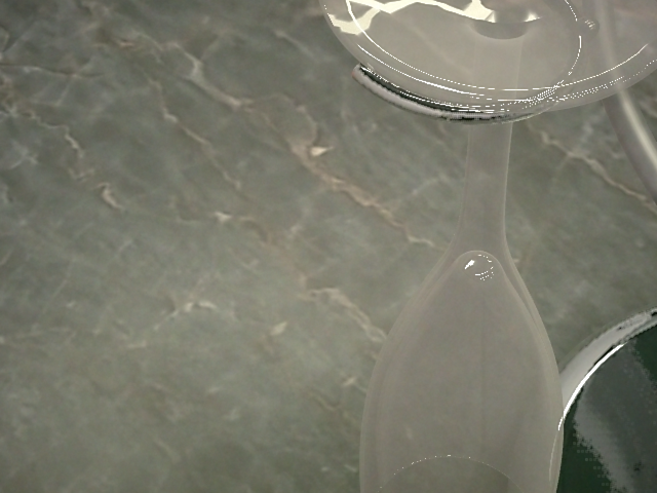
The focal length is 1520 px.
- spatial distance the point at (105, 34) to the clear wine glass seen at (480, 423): 308 millimetres
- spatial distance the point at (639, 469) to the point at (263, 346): 134 millimetres
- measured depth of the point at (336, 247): 539 millimetres
